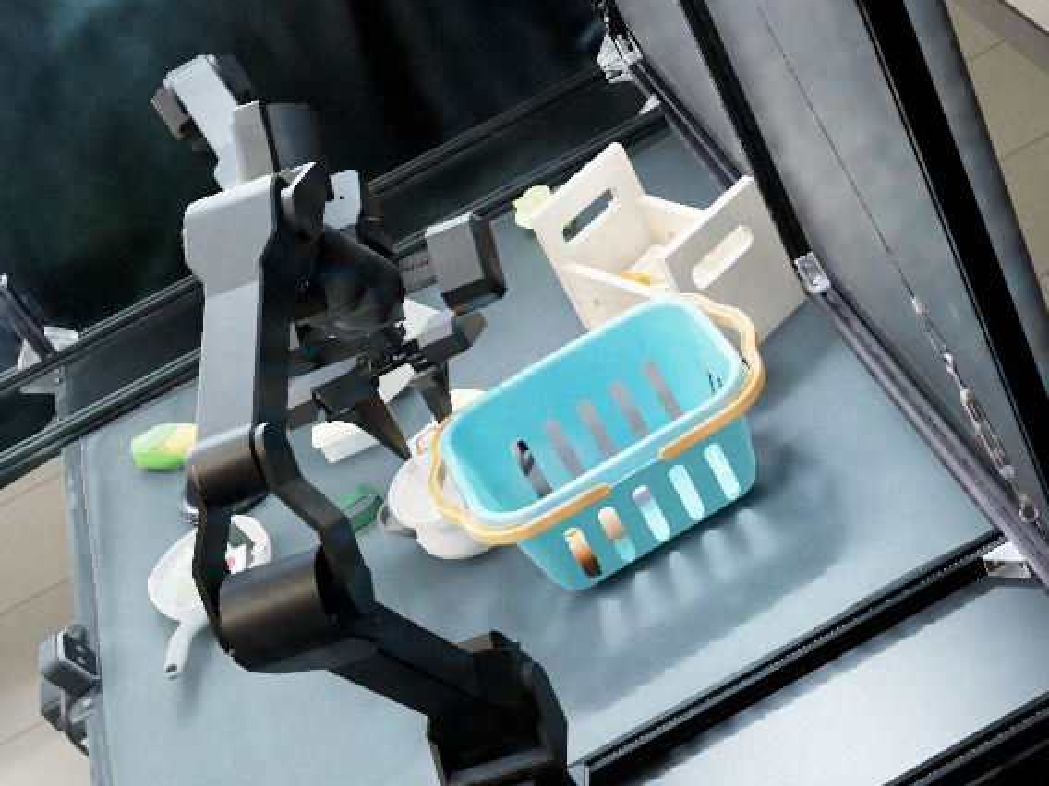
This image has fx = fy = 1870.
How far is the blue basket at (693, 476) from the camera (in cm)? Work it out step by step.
Real size ~ 26.5 cm
Edge pixels: (468, 531), (758, 357)
Size in pixels = sqrt((758 - 468)**2 + (531 - 357)**2) = 338 px
Depth = focal length * real size / size in pixels = 1870 * 26.5 / 338 = 146.6 cm
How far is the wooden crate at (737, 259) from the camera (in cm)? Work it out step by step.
Real size ~ 23.9 cm
Edge pixels: (534, 231), (784, 249)
Size in pixels = sqrt((784 - 534)**2 + (249 - 231)**2) = 251 px
Depth = focal length * real size / size in pixels = 1870 * 23.9 / 251 = 178.1 cm
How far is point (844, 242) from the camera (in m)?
1.550
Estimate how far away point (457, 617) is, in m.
1.568
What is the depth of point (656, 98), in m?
2.087
